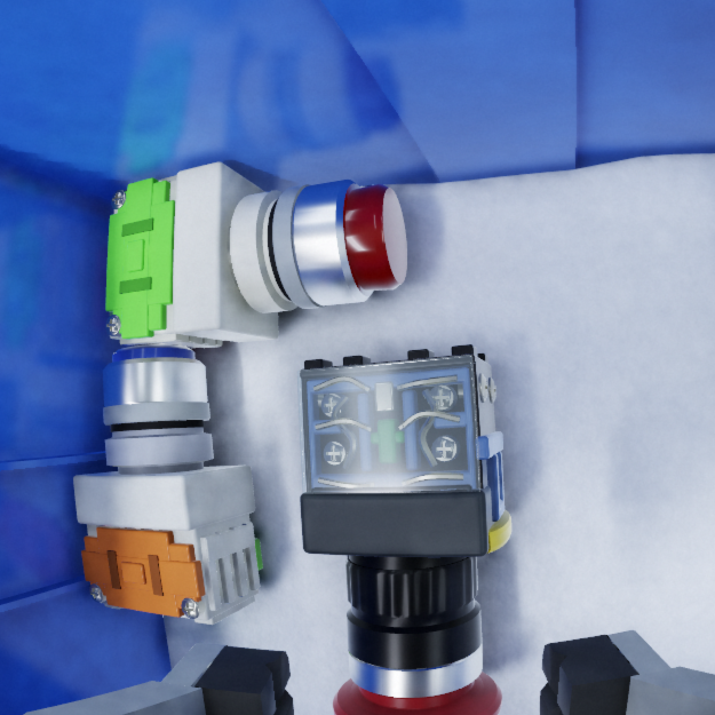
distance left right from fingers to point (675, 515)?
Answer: 5.8 cm to the right
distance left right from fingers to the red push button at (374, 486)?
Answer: 0.8 cm to the left
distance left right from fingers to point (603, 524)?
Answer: 4.2 cm to the right
